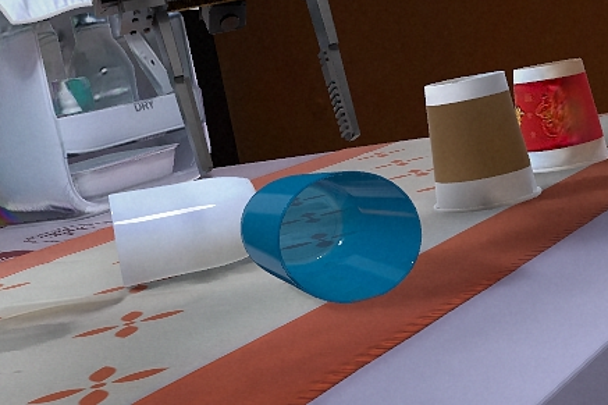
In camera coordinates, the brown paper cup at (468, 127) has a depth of 26.6 inches.
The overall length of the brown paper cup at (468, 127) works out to 3.4 inches.
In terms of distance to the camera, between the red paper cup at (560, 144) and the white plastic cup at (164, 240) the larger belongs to the red paper cup.
